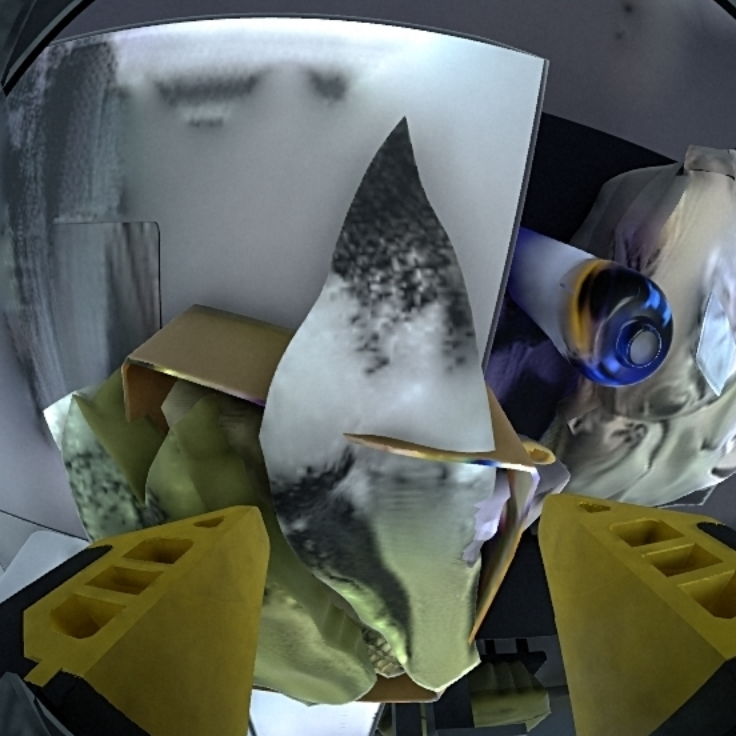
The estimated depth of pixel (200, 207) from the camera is 5.0 in.
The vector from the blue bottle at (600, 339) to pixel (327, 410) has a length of 6.7 in.
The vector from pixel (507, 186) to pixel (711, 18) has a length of 45.3 in.
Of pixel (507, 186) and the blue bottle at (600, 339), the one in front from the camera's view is pixel (507, 186).
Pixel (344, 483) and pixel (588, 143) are 21.1 in apart.
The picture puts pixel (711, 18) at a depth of 22.0 in.
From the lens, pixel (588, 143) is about 17.7 in away.
